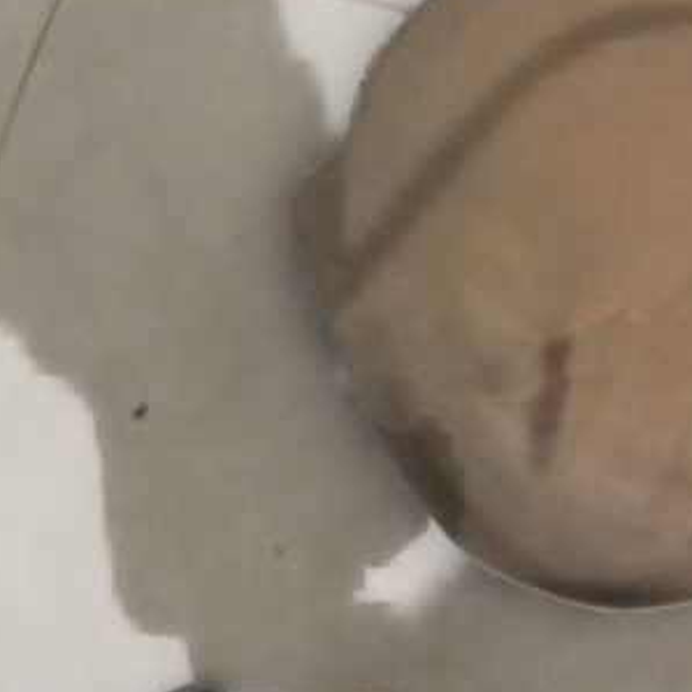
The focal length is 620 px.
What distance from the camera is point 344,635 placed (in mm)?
172

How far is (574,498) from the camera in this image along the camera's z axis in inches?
5.56

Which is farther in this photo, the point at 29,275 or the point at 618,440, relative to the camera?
the point at 29,275

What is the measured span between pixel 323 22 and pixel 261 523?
0.145m

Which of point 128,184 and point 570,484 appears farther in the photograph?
point 128,184

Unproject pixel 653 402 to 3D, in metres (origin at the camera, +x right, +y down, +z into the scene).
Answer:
(0.075, 0.013, 0.138)

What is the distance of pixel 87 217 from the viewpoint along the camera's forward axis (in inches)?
6.69

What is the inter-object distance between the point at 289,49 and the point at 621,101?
9.1cm

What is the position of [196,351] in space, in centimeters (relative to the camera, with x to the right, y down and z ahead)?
(-4.2, 0.1, 17.0)

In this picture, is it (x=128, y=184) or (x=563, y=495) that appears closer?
(x=563, y=495)

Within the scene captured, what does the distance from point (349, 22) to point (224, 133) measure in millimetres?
48

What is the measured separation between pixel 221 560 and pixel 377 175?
117 mm

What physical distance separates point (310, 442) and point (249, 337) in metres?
0.033

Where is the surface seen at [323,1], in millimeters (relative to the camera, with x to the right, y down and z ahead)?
(-8, -101, 161)

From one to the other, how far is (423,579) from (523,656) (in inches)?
1.68

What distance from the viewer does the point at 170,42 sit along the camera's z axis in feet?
0.541

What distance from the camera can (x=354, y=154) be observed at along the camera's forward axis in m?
0.144

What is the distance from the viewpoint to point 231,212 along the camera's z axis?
0.167 meters

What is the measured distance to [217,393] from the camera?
0.170m

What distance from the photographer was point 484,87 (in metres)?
0.137

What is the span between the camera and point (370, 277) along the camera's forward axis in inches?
5.64
